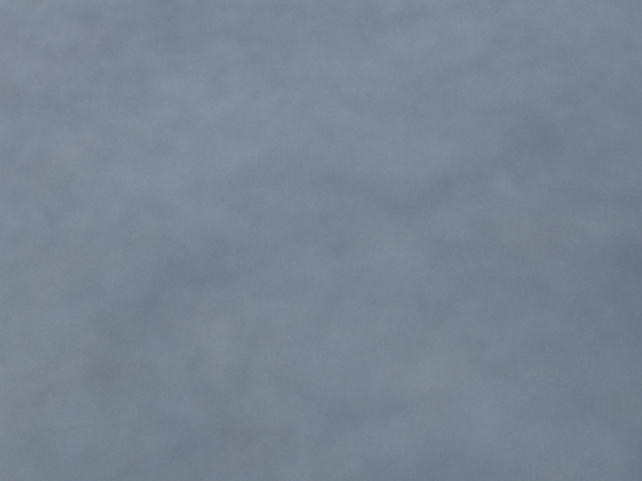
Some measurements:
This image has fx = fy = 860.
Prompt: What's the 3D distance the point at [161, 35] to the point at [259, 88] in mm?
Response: 37 mm

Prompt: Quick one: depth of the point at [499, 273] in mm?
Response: 147 mm

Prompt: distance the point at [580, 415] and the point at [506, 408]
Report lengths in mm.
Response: 11 mm

